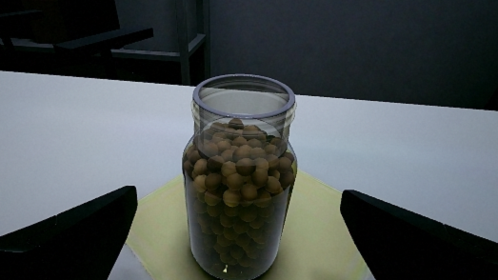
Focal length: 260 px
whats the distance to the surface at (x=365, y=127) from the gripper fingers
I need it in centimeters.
18.3 centimeters
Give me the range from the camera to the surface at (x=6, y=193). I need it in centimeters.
16.8 centimeters
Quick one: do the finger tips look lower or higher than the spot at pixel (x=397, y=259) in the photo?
higher
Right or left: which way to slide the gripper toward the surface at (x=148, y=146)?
left
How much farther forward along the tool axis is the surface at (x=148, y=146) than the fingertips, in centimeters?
10.1 centimeters
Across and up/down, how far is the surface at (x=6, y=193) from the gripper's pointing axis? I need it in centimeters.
left: 14.9 centimeters, then down: 2.6 centimeters
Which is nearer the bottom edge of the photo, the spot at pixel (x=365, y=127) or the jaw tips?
the jaw tips
